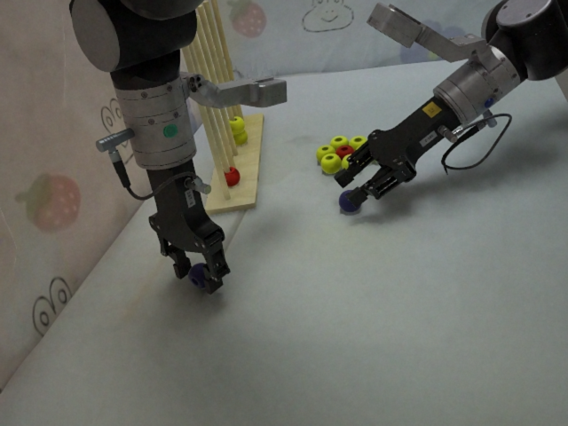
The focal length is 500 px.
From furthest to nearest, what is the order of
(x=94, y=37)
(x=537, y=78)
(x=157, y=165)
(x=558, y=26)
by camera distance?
(x=537, y=78) > (x=558, y=26) > (x=157, y=165) > (x=94, y=37)

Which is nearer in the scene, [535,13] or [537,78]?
[535,13]

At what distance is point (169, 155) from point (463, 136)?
0.357 meters

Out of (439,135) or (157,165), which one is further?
(439,135)

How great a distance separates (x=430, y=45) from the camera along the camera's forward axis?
1.677 ft

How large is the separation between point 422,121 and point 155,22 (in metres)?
0.315

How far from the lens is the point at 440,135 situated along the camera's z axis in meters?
0.564

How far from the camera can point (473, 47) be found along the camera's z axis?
1.715ft

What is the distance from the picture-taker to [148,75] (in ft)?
1.335

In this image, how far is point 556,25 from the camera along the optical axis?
51.6 cm

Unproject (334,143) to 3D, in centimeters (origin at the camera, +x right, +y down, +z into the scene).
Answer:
(7.2, -10.0, 71.9)

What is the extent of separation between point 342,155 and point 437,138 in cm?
15.7

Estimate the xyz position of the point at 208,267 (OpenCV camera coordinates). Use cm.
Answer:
(-7.7, 5.6, 51.2)

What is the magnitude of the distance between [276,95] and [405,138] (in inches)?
6.13

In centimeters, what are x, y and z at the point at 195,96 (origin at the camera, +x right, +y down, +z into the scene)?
(-8.4, -11.1, 47.6)

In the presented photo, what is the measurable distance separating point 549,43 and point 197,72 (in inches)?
15.43

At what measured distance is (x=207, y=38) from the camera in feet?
2.298

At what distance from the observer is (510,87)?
0.545 metres

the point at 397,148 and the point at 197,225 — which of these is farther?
the point at 397,148

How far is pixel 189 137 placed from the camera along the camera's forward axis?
45.0 centimetres

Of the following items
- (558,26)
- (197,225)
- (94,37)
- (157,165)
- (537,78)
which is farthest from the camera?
(537,78)

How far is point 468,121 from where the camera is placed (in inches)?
21.89

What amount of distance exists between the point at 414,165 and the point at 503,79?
0.129 m
